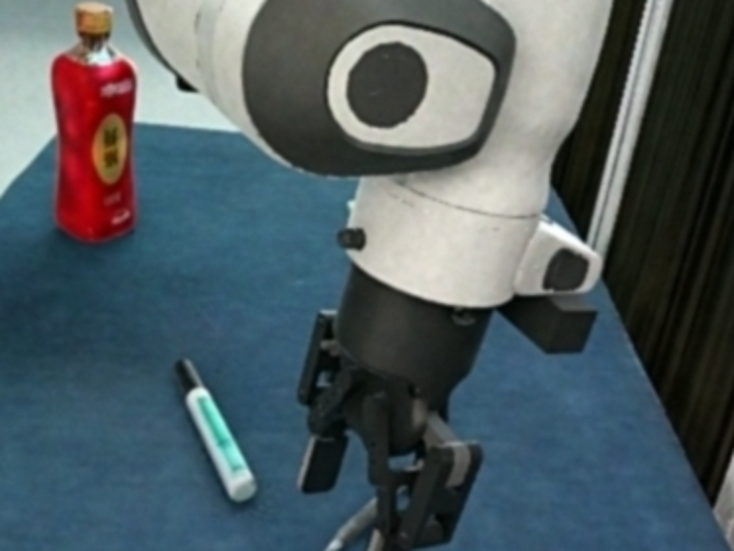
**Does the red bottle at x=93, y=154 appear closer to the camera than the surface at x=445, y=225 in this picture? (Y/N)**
N.

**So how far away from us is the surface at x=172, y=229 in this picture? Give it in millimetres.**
Approximately 922 mm.

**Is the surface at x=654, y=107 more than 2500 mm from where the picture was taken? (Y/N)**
N.

